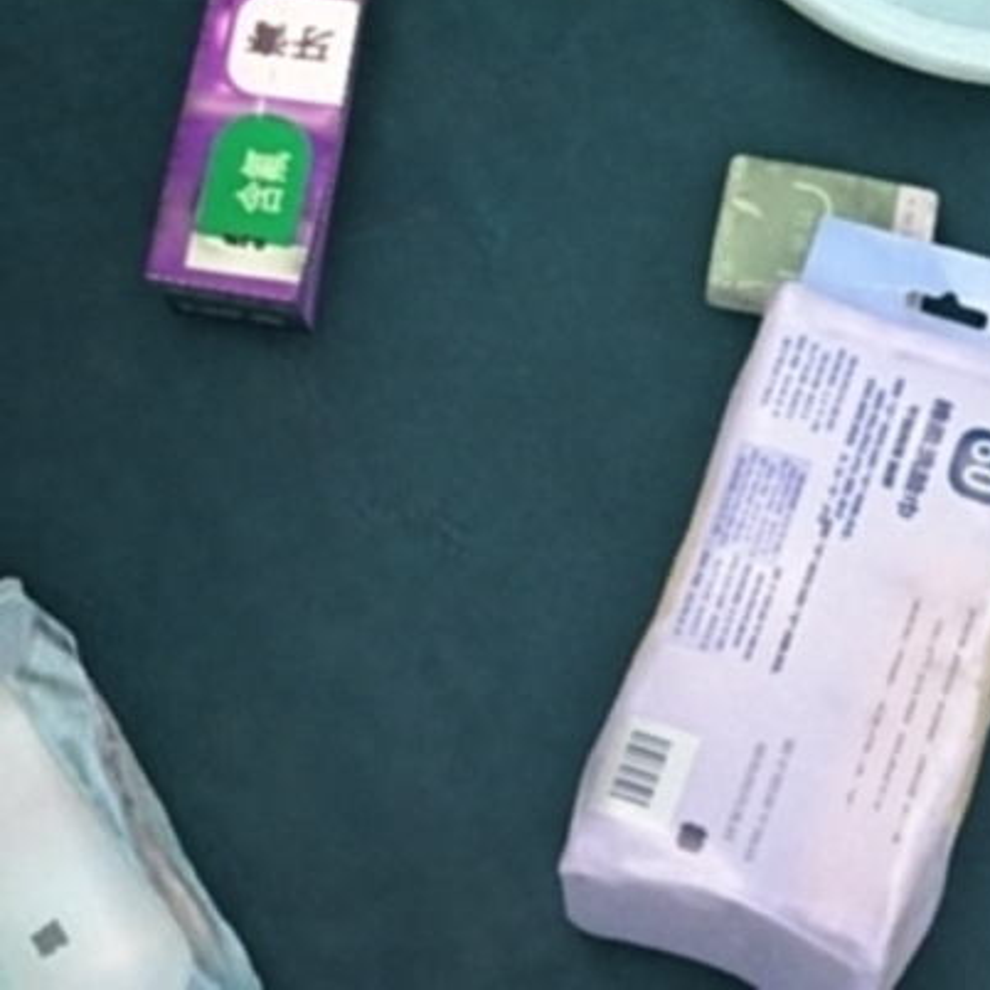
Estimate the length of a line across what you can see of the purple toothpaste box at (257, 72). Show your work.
Actual size ~ 5.6 cm
Endpoints: (194, 61), (351, 89)
Size in the image = sqrt((351 - 194)**2 + (89 - 61)**2) = 159 px
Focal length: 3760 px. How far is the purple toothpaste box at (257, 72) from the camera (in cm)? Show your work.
Depth = focal length * actual size / size in the image = 3760 * 5.6 / 159 = 132.4 cm
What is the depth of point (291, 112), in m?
1.309
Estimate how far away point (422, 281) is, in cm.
133.4
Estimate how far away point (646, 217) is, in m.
1.350
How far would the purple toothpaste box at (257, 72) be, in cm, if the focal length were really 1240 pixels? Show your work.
Depth = focal length * actual size / size in the image = 1240 * 5.6 / 159 = 43.7 cm
